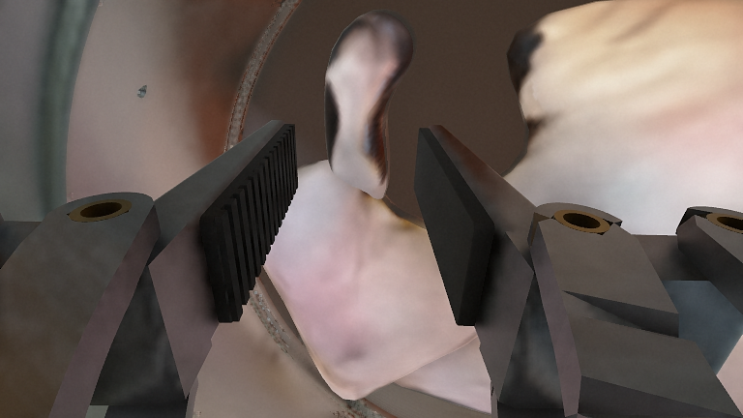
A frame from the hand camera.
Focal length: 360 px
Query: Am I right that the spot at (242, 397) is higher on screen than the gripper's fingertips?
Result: No.
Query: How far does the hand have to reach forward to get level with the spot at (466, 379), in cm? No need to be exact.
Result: Around 3 cm to go.
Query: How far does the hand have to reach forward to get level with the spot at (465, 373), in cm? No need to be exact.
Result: Around 3 cm to go.
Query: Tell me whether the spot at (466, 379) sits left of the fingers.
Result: no
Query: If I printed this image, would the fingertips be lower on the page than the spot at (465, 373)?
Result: No.
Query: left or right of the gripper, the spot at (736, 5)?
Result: Right, no doubt.
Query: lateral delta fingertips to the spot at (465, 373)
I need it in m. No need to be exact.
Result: 0.06 m to the right, more or less.
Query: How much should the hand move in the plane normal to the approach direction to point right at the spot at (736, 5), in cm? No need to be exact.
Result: Go 11 cm to the right and 4 cm up.
